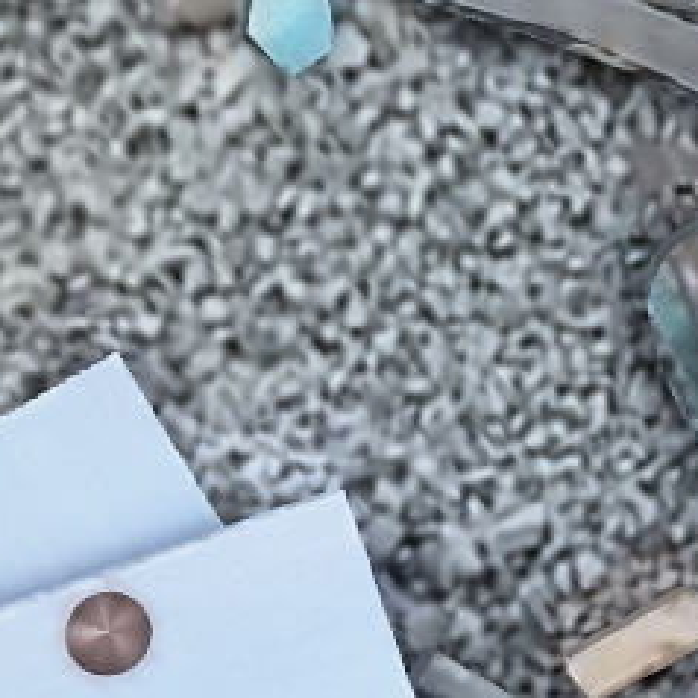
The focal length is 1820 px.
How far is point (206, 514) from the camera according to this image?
0.648 m

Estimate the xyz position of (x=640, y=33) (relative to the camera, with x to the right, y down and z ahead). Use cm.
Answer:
(11.0, -11.9, 68.8)

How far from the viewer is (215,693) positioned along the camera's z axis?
628 mm

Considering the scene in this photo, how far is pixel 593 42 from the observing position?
68.5cm

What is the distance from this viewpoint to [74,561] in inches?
25.22

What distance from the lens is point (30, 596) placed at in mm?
630

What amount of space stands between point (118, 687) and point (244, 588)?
0.054m

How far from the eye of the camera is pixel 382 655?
25.12 inches

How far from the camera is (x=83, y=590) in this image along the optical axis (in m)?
0.623

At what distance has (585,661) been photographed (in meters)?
0.676

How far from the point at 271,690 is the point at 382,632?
1.72 inches

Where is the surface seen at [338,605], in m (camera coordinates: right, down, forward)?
(-0.004, 0.090, 0.636)

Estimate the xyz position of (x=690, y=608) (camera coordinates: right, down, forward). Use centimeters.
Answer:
(13.0, 9.9, 68.5)

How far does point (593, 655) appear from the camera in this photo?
67.6cm
